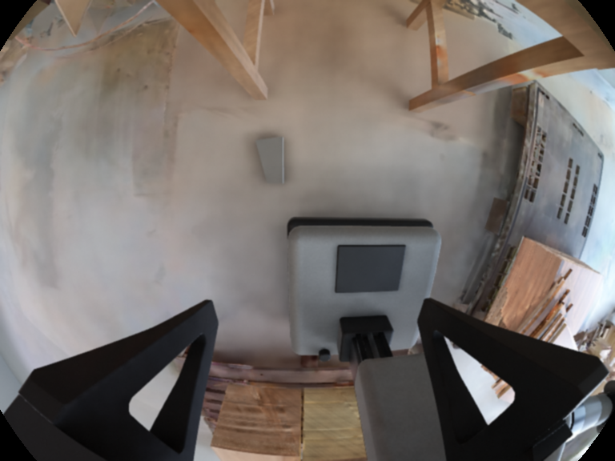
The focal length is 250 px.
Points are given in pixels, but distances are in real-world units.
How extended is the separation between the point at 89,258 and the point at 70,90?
2.815 ft

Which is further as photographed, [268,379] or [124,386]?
[268,379]

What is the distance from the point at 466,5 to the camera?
0.560 meters

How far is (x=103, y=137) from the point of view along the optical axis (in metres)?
0.725

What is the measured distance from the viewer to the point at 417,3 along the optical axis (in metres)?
0.584

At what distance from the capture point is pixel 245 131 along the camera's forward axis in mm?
748

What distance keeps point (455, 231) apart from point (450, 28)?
83.3 cm

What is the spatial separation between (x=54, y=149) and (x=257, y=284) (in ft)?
4.199

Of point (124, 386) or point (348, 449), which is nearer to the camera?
point (124, 386)

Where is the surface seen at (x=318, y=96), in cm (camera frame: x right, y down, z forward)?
(3.5, -43.6, 71.5)

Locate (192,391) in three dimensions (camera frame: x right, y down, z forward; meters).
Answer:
(-0.041, 0.058, 0.068)

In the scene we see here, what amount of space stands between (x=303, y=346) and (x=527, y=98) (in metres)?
1.305

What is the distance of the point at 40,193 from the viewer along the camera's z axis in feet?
2.552

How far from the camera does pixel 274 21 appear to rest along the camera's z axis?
0.627m

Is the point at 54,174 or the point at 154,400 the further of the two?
the point at 154,400

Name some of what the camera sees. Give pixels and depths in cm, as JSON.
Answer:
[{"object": "wooden board", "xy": [555, 295], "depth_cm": 47.7}, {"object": "gray pallet", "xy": [545, 202], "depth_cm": 67.3}, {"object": "gray tapered block", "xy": [274, 152], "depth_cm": 73.5}]

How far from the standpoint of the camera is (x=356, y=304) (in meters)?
0.718

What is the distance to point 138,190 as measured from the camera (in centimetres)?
79.7
